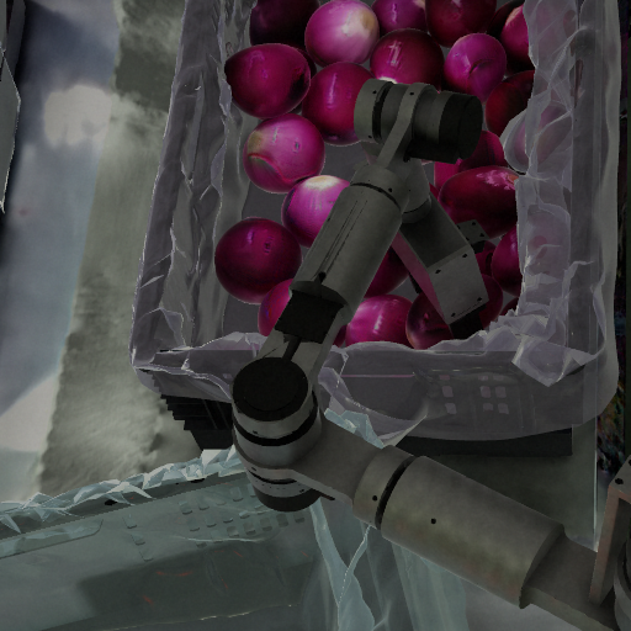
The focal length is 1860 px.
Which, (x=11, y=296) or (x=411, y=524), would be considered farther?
(x=11, y=296)

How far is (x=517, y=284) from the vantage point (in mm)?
1722

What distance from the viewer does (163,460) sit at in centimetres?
180.8

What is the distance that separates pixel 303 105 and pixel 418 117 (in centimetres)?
49.3

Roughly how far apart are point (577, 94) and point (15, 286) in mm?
626

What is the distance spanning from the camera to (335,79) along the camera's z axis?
191.9 cm

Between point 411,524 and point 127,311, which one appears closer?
point 411,524

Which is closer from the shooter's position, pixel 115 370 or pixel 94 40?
pixel 115 370

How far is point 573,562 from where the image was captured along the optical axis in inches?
50.91

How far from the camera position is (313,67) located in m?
1.96

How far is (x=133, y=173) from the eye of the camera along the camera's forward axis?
1998 mm

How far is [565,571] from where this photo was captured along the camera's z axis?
1.29 meters

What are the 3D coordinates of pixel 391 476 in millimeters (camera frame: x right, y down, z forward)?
(54, 115, 1322)

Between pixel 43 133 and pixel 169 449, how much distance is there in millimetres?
431

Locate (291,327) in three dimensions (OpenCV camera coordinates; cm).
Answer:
(-1.8, 0.9, 136.3)

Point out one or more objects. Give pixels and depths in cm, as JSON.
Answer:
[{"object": "lined plastic crate", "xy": [488, 382], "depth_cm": 157.9}]

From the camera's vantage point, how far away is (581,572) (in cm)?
128.7

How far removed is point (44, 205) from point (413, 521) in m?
0.82
